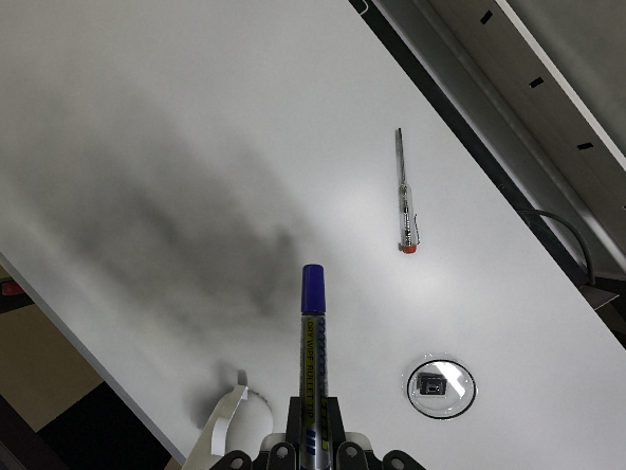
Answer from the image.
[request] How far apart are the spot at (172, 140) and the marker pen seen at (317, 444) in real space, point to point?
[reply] About 12.9 inches
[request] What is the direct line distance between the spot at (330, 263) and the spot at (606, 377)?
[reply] About 13.8 inches
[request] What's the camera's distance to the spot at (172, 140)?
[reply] About 10.0 inches
